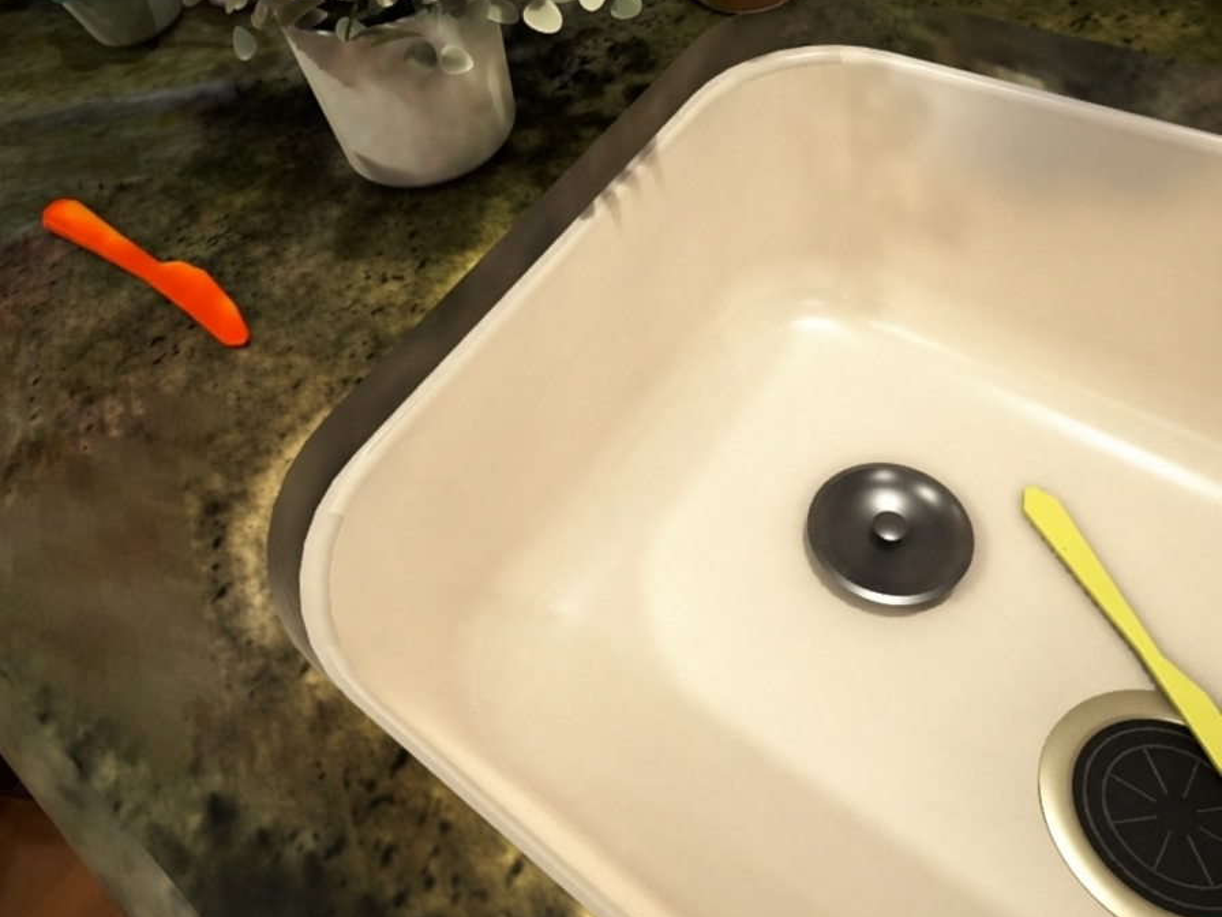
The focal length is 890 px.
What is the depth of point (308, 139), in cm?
48.4
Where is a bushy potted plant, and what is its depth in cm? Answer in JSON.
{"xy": [413, 111], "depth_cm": 39.9}
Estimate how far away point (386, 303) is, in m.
0.40
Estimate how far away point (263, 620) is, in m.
0.32
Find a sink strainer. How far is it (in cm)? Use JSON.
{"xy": [877, 519], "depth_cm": 50.1}
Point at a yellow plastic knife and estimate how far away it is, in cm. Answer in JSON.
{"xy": [1109, 597], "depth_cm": 46.9}
